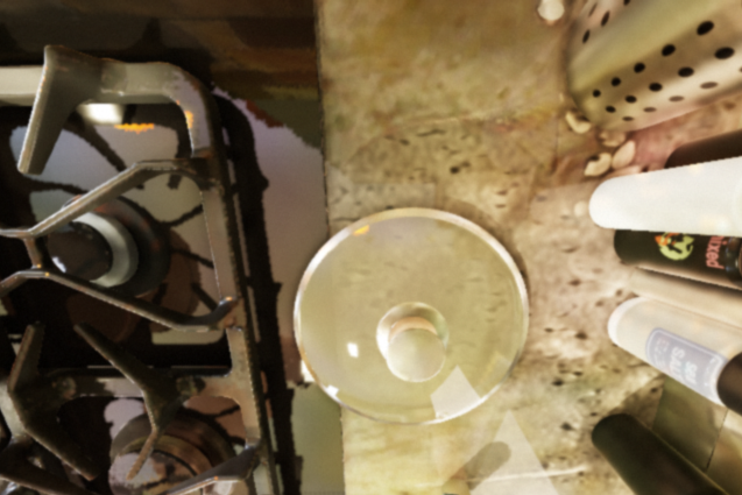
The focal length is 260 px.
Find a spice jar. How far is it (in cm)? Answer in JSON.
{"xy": [668, 338], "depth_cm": 17.5}
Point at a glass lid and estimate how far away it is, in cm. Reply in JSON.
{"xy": [386, 276], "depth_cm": 19.1}
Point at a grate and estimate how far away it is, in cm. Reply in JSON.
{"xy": [162, 388], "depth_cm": 19.4}
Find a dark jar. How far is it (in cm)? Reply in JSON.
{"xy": [637, 465], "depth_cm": 20.5}
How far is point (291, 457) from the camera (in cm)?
26.5
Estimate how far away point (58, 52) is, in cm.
13.5
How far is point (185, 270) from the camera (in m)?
0.22
